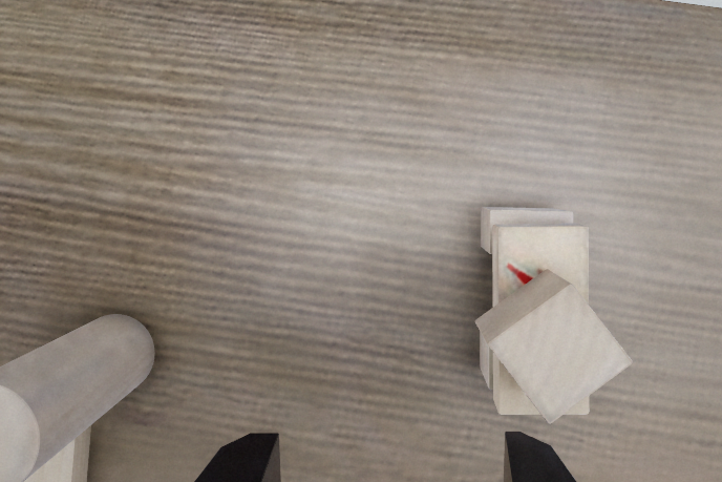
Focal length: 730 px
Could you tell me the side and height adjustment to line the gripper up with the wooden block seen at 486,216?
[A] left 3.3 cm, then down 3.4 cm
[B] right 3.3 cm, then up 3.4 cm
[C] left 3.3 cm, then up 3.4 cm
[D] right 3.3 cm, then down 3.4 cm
[B] right 3.3 cm, then up 3.4 cm
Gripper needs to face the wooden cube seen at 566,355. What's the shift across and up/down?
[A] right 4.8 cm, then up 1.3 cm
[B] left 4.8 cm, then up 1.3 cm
[A] right 4.8 cm, then up 1.3 cm
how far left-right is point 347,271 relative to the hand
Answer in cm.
left 1.8 cm
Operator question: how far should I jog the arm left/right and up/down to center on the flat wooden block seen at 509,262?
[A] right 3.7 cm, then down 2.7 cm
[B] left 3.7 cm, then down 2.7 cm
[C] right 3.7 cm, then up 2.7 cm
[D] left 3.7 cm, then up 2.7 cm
[C] right 3.7 cm, then up 2.7 cm
